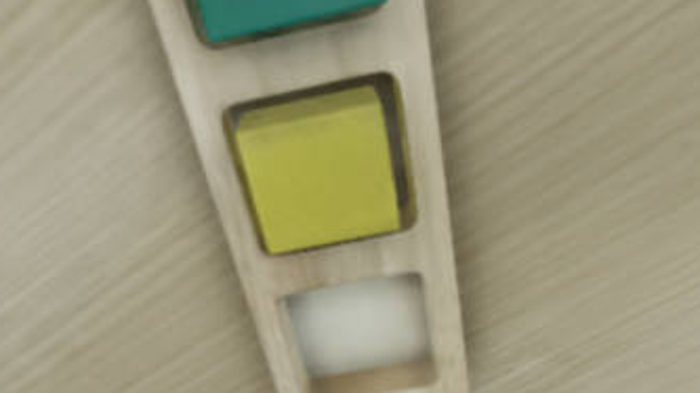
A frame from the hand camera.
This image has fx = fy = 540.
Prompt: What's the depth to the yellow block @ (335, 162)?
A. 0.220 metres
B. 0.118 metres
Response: B.

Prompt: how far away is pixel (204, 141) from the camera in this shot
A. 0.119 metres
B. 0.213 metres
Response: A.

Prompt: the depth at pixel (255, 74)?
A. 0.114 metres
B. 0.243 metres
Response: A.

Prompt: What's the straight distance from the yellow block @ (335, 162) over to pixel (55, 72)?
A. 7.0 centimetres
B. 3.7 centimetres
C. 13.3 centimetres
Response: A.

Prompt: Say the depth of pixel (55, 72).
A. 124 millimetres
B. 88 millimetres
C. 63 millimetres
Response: A.

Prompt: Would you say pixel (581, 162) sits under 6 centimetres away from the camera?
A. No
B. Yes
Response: A.

